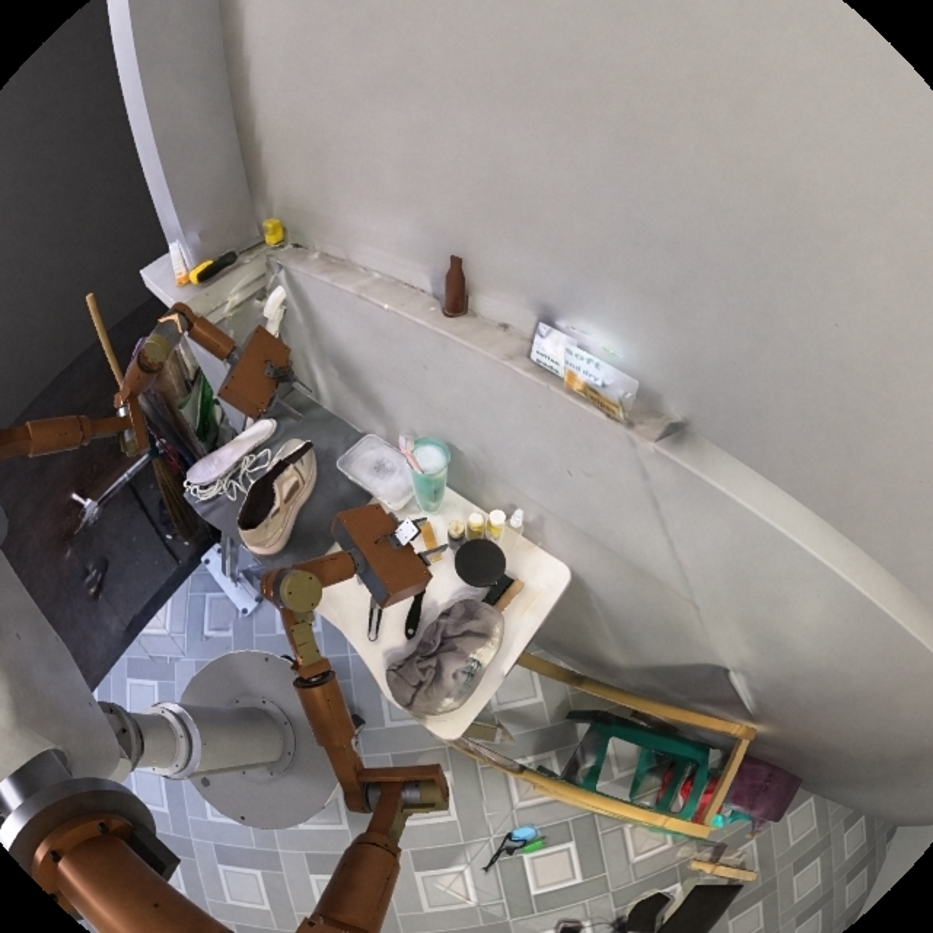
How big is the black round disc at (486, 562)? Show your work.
Physical size ≈ 9.6 cm
Endpoints: (454, 562), (505, 562)
Size in pixels = 505 − 454 = 51 px
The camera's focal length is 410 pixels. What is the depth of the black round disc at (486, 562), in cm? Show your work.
Distance = focal length × physical size ÷ size in pixels = 410 × 9.6 ÷ 51 = 77.2 cm
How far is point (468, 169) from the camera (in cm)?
39.9
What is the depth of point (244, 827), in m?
0.915
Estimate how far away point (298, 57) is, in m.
0.349
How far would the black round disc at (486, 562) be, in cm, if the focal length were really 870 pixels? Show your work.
Distance = focal length × physical size ÷ size in pixels = 870 × 9.6 ÷ 51 = 163.8 cm
